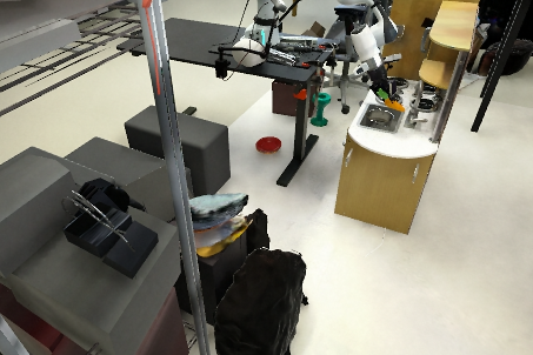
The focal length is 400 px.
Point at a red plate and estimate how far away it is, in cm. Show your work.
Pixel: (267, 143)
Edges: (255, 144), (280, 144)
Apparent span = 280 - 255 = 25 px
True span ≈ 17.5 cm
Distance = focal length × true span / apparent span = 400 × 17.5 / 25 = 280.0 cm
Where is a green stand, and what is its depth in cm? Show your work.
Pixel: (321, 101)
Edges: (317, 126), (327, 94)
Apparent span = √((327 - 317)² + (126 - 94)²) = 34 px
True span ≈ 24.4 cm
Distance = focal length × true span / apparent span = 400 × 24.4 / 34 = 287.1 cm
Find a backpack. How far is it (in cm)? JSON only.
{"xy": [272, 309], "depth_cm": 145.7}
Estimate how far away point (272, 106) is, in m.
3.101
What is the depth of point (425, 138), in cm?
178.8
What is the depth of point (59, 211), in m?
1.069
